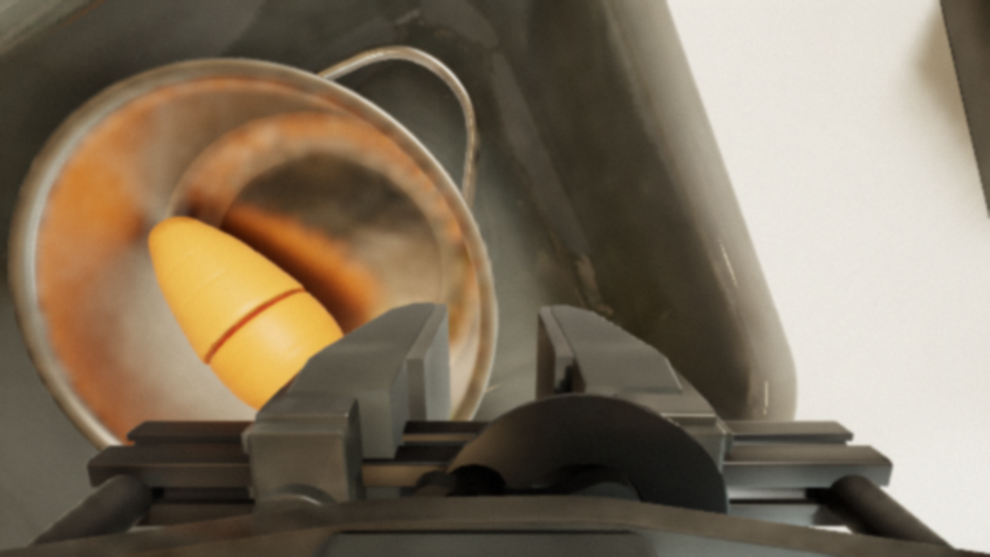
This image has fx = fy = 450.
1. Does reaching the point at (x=144, y=208) mean moving the hand left or right?
Left
2. Quick one: lateral offset from the jaws to the orange carrot located at (x=225, y=285)?
Left: 7.9 centimetres
3. How far left/right, up/down and in/out from the fingertips is the point at (x=22, y=460)?
Left: 15.2 centimetres / down: 5.1 centimetres / forward: 3.4 centimetres
4. Which side of the fingers is the point at (x=854, y=3) on, and how far over?
Right: 7.4 centimetres
